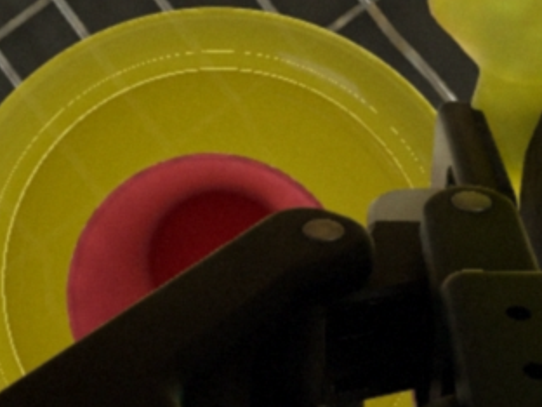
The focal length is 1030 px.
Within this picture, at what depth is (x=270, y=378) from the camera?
0.132 meters

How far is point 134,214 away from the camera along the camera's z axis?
1.037 ft

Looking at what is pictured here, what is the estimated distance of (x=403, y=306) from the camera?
0.120 meters

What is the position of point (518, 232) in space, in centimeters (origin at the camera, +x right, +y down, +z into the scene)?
(2.9, 0.3, 11.9)

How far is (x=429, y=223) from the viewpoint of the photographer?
12.1 centimetres

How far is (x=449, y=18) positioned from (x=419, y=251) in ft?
0.104

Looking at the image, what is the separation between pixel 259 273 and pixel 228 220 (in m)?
0.243

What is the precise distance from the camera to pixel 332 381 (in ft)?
0.401

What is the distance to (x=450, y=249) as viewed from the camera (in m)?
0.115

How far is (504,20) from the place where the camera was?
0.419ft

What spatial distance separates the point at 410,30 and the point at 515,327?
0.340 m

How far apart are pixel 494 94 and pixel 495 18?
2.8 cm

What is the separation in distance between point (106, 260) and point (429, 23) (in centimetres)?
18.6

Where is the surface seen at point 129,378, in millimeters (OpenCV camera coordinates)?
(-13, 16, 96)

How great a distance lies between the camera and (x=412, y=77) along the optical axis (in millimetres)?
422

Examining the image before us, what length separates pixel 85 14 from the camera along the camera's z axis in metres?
0.427

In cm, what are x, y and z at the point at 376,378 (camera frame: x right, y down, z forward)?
(1.3, 2.1, 12.4)
